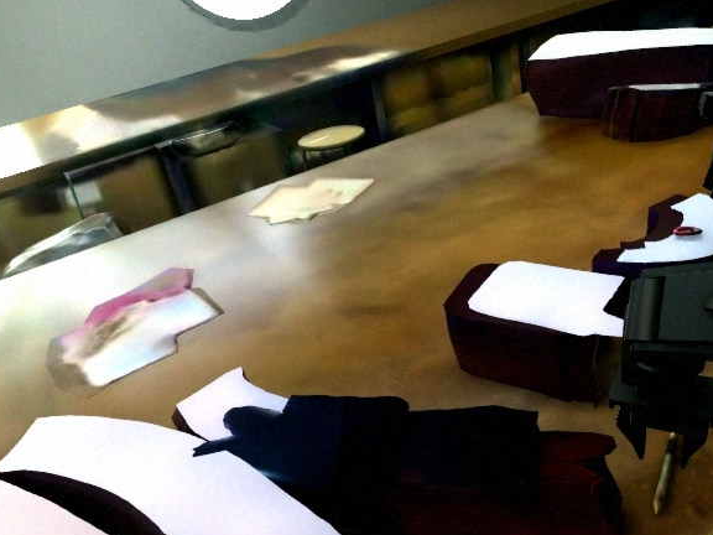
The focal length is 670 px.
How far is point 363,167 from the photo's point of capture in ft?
6.367

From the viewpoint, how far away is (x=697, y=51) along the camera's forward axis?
165.7 centimetres

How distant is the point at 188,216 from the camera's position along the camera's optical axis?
1862 millimetres

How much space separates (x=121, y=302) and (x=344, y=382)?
64.5 cm

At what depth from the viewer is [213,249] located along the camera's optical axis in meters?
1.609

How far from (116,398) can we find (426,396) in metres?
0.527

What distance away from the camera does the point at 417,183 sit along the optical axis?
1.737 metres

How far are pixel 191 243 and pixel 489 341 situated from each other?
0.965 metres

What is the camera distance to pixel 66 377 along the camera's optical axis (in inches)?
47.29

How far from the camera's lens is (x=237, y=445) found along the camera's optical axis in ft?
2.572

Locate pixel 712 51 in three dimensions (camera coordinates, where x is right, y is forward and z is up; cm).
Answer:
(85.9, 163.7, 52.2)

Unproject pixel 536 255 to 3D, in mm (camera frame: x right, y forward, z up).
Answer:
(341, 1273, 22)

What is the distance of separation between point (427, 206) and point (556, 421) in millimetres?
808

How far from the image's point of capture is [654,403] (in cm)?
68.9

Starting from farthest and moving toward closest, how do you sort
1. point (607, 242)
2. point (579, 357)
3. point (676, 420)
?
point (607, 242)
point (579, 357)
point (676, 420)

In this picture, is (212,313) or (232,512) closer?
(232,512)

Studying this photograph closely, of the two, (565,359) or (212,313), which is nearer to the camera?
(565,359)
